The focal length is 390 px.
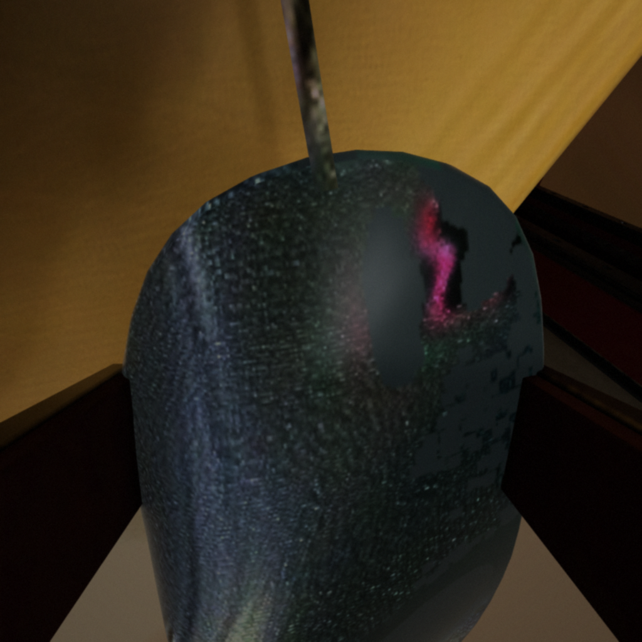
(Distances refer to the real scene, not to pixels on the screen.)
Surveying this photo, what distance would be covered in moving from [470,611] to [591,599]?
0.054 meters

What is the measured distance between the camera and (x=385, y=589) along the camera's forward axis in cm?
6.8

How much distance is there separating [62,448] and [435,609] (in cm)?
7.7

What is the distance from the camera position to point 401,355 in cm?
5.7

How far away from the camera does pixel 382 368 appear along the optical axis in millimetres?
57

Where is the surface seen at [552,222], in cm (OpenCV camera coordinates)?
(19.6, -8.3, 32.9)

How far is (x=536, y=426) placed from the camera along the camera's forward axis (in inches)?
2.40

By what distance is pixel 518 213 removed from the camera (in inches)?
14.18

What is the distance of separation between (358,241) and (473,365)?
0.087 feet

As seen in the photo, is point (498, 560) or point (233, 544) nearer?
point (233, 544)

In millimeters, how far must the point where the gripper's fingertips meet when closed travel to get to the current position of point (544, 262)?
252

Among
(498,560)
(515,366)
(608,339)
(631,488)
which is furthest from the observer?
(608,339)

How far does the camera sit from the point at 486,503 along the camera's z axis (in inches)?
2.86

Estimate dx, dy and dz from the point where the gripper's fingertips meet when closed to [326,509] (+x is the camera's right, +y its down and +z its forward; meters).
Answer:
(0.000, 0.009, -0.014)

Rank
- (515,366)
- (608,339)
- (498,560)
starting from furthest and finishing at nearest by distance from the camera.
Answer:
1. (608,339)
2. (498,560)
3. (515,366)

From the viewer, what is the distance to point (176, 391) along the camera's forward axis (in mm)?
60

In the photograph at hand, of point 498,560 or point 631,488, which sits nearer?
point 631,488

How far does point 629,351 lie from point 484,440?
210mm

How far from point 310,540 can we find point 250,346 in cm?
3.2

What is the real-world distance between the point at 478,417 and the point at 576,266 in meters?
0.234

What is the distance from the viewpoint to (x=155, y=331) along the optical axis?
0.060m

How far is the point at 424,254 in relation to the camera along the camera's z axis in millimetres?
56

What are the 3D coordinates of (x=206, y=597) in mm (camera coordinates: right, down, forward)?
(-18, 44, 61)

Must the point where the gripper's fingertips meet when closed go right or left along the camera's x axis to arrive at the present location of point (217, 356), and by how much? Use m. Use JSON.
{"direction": "left", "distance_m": 0.016}

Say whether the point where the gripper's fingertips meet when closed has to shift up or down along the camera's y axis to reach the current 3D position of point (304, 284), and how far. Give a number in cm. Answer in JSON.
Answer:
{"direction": "up", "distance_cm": 2.5}

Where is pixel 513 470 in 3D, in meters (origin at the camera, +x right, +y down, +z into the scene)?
(0.034, 0.026, 0.068)
